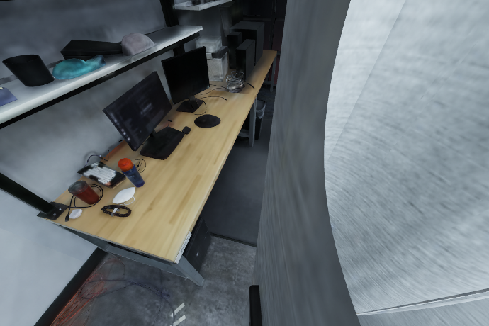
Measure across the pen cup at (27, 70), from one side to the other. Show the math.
True size ≈ 12.5 cm
Opposite edges: (19, 79), (40, 58)
Size in the image = √((40 − 19)² + (79 − 58)²) = 30 px
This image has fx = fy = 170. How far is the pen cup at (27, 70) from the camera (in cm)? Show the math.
Depth = focal length × true size ÷ size in the image = 170 × 12.5 ÷ 30 = 70.8 cm
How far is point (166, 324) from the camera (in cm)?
125.5
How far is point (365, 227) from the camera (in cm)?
16.4
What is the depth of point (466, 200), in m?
0.09
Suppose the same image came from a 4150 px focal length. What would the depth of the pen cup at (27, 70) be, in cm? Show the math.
Depth = focal length × true size ÷ size in the image = 4150 × 12.5 ÷ 30 = 1729.2 cm
